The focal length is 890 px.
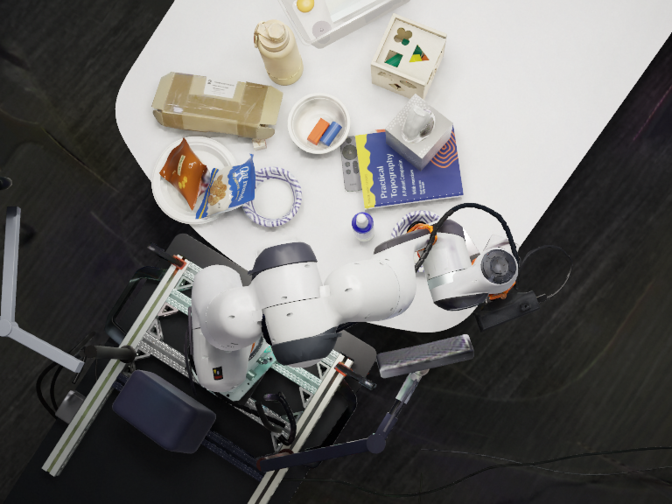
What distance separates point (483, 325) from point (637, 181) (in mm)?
1351

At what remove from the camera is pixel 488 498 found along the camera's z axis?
2852 mm

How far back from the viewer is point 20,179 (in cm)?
310.5

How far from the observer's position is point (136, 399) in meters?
2.029

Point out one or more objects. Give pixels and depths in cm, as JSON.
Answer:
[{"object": "blue textbook", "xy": [379, 172], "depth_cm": 219.0}, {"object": "wooden shape sorter", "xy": [414, 30], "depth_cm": 214.4}, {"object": "tan water bottle", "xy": [290, 66], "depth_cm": 217.4}, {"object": "cardboard package", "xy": [191, 109], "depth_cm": 221.4}]

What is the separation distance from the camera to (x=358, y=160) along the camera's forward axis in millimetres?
2234

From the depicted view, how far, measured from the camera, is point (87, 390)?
7.202ft

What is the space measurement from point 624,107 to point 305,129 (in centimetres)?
129.7

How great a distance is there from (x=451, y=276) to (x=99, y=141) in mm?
1771

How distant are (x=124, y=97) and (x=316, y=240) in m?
0.625

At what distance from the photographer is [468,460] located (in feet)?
9.425

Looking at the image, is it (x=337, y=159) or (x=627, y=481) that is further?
(x=627, y=481)

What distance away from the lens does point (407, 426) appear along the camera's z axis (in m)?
2.901

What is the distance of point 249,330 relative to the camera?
153.7 cm

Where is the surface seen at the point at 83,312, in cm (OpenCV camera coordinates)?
(-85.4, 20.6, 302.3)

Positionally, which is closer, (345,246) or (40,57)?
(345,246)

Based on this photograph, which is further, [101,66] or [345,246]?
[101,66]

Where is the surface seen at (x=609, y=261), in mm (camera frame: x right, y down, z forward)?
(899, 30, 2936)
